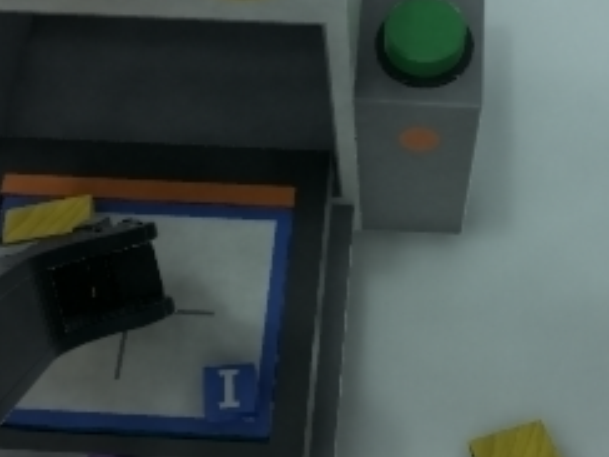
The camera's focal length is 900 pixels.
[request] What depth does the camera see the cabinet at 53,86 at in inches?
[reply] About 14.4 in
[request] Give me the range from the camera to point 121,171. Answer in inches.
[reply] About 12.7 in
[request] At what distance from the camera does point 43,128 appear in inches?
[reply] About 14.1 in
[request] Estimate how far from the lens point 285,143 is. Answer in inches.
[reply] About 13.6 in
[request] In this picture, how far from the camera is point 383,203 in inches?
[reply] About 13.1 in
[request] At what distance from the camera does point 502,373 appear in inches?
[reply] About 12.8 in
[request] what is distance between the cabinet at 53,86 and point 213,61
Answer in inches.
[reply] About 2.5 in
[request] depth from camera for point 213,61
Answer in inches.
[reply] About 14.4 in
